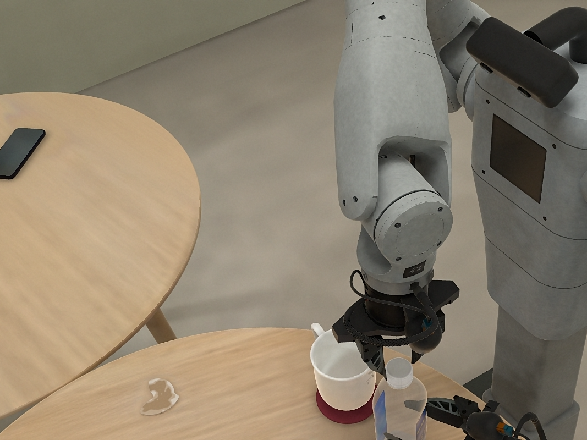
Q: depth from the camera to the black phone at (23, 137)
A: Around 1.81m.
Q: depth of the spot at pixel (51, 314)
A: Around 1.44m.
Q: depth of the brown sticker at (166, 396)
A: Around 1.29m.
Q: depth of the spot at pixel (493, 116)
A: Around 1.00m.
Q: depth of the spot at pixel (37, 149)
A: Around 1.79m.
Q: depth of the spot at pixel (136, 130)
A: Around 1.80m.
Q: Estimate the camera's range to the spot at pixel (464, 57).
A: Around 1.08m.
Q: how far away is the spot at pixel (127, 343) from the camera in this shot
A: Around 2.40m.
